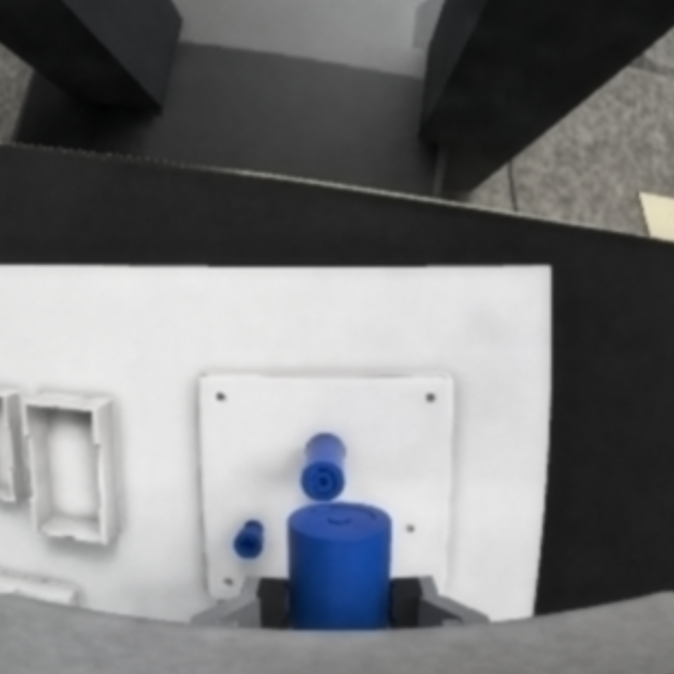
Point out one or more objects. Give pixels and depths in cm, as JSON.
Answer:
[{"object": "blue cylinder", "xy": [329, 482], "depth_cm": 20.9}]

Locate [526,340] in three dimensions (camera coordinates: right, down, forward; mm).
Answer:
(86, 3, 255)

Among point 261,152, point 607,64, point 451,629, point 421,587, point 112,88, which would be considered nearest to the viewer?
point 451,629

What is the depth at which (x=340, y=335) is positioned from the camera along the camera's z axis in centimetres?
25.5

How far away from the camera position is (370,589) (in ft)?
0.55

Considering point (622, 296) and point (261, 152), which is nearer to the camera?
point (622, 296)

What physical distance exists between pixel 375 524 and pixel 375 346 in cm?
9.6

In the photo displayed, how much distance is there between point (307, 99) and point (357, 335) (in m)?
0.58

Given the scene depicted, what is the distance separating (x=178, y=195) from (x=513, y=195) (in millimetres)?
891

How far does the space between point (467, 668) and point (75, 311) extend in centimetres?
22.3

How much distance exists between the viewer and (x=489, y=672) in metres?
0.11

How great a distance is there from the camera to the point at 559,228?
0.26m

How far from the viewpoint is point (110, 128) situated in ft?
2.44

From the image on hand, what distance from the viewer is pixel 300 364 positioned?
0.26 m

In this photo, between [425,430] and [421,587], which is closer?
[421,587]

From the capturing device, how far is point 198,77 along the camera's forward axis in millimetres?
738

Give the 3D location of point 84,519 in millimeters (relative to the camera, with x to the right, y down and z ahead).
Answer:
(-124, 95, 262)

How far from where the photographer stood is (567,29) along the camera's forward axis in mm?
369
